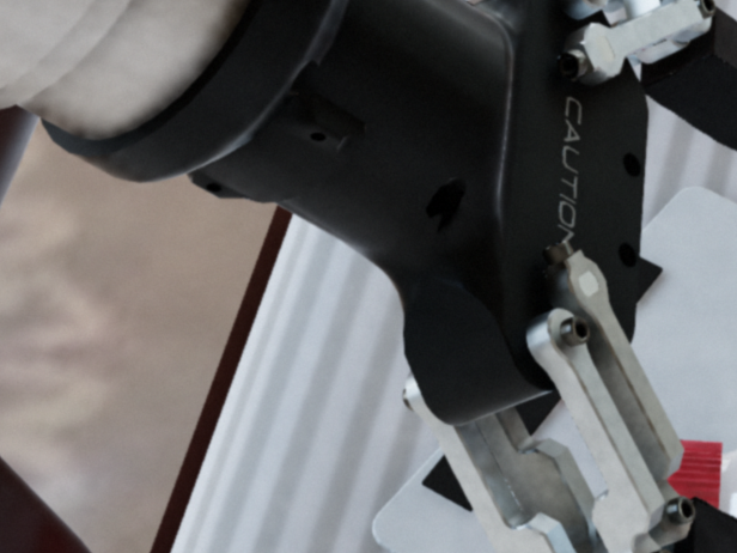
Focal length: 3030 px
Point column 96, row 220 is at a depth of 1340 mm.
The camera is separated from point column 316, row 374 by 739 mm.
The camera's distance to point column 507, row 97 comes out to 538 mm.
Point column 61, row 490 has a depth from the camera of 1255 mm.
Measured from the camera, point column 139, row 271 is 1322 mm away.
